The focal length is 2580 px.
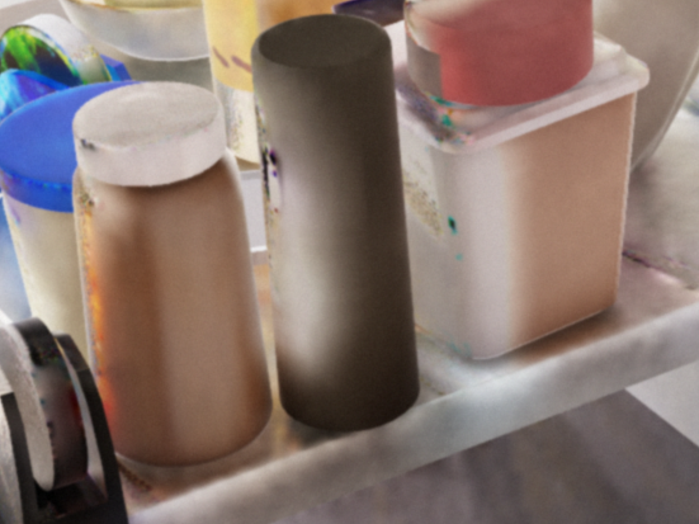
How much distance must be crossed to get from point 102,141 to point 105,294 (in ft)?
0.258

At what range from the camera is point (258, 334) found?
49.61 inches

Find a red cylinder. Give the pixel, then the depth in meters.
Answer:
[461, 23], 1.236 meters

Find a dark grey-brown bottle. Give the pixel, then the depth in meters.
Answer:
(348, 126), 1.193 meters

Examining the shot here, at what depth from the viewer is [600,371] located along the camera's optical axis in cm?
134.5

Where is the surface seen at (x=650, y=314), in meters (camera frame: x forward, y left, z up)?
(1.356, -0.158, -0.027)

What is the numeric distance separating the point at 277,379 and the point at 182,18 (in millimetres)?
365

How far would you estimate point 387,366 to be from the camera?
4.146 ft

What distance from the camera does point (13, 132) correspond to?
1.335m

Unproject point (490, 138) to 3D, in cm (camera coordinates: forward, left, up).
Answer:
(124.4, -6.8, 5.9)

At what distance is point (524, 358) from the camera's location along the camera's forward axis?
4.352ft

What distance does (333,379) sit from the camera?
1260 millimetres

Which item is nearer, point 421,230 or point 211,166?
point 211,166

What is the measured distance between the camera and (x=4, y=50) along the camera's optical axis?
1.497 metres

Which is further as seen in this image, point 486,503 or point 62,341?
point 486,503

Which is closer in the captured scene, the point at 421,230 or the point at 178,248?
the point at 178,248

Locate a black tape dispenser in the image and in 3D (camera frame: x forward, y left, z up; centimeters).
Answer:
[3,400], at (117.9, 15.8, -6.3)

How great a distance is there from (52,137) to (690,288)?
0.347 metres

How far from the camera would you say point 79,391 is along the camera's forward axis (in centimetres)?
119.7

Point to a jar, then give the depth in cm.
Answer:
(152, 302), 121.4 cm

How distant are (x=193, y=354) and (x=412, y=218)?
14.9 centimetres
